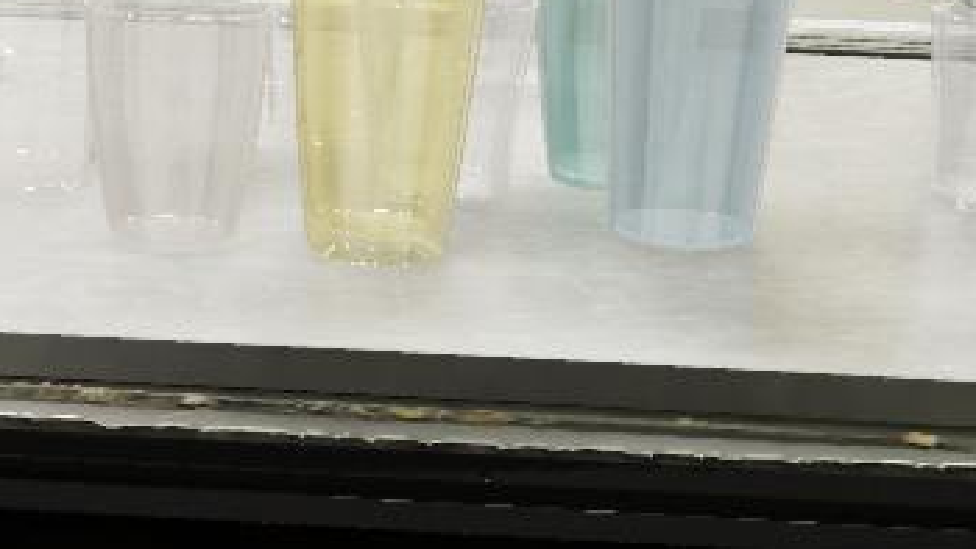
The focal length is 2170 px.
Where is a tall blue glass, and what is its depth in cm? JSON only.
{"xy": [692, 185], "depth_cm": 91.3}
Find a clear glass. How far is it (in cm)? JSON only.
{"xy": [151, 157], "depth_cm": 87.2}
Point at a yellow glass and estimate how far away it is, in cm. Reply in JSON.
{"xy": [414, 87], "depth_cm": 85.5}
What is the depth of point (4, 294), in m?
0.82
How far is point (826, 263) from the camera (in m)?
0.91
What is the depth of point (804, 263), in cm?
91.0
